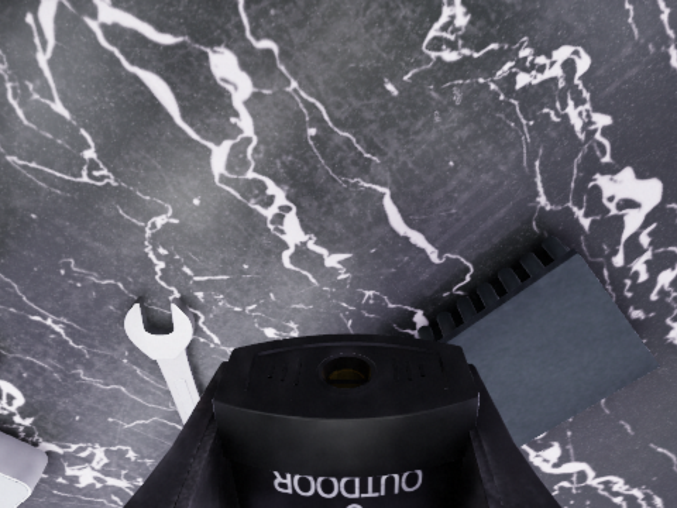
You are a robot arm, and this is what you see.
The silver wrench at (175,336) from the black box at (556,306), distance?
0.191 m
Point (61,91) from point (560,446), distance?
0.357 m
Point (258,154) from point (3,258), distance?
0.129 m
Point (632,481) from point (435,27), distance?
0.368 m
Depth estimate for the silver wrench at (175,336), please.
0.238 m
